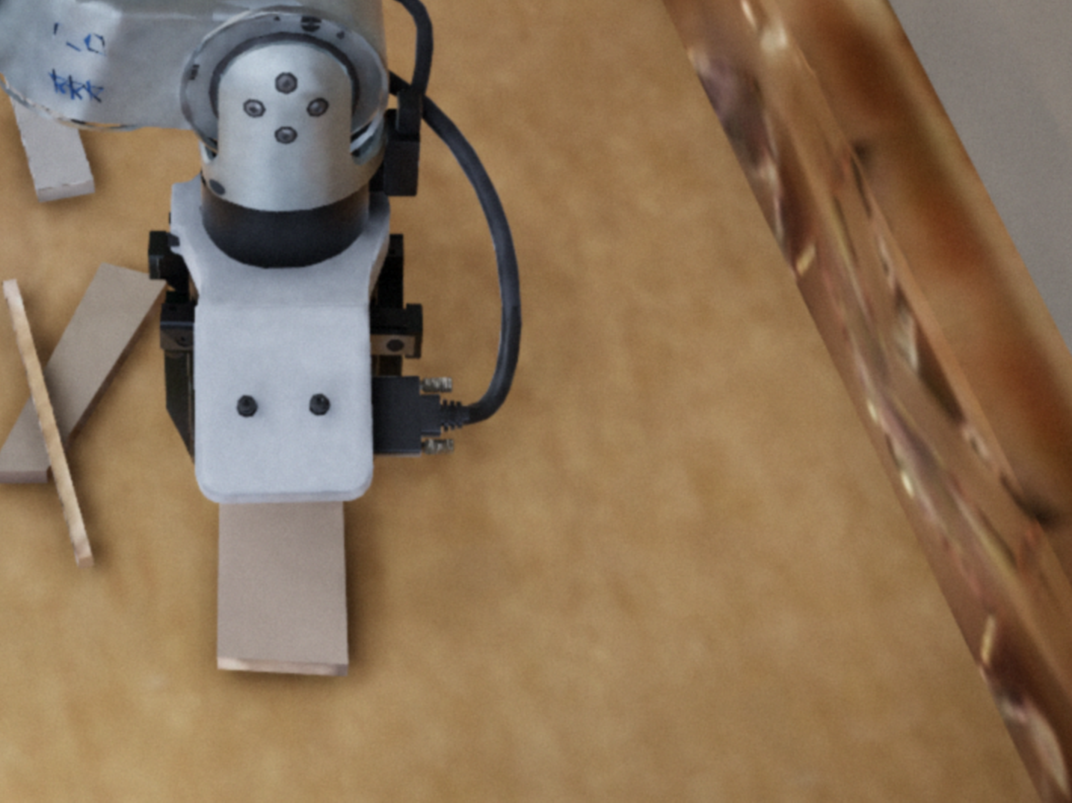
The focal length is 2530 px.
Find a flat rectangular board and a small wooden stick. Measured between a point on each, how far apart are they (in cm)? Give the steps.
Flat rectangular board: at (302, 589), depth ≈ 79.5 cm
Small wooden stick: at (49, 415), depth ≈ 83.2 cm
Difference in the image plane ≈ 10.1 cm
Depth difference = 83.2 - 79.5 = 3.7 cm
Total distance = sqrt(difference in the image plane^2 + depth difference^2) = sqrt(10.1^2 + 3.7^2) = 10.8 cm
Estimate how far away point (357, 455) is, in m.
0.70
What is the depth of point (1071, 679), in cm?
75.1
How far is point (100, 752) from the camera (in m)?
0.79
